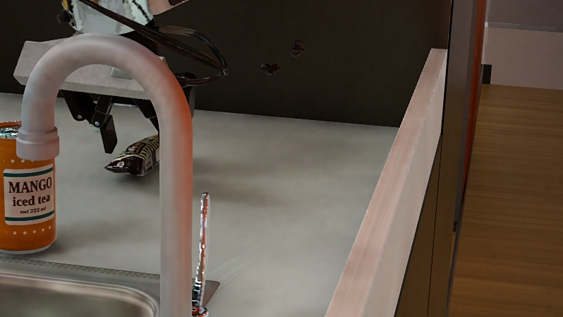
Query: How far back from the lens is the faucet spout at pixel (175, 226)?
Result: about 58.1cm
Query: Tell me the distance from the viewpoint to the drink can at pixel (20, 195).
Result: about 88.3cm
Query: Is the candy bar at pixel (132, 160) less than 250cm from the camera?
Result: yep
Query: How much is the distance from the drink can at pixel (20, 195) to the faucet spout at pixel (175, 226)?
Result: about 34.1cm
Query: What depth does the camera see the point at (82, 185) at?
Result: about 108.2cm
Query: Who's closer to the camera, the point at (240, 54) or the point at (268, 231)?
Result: the point at (268, 231)
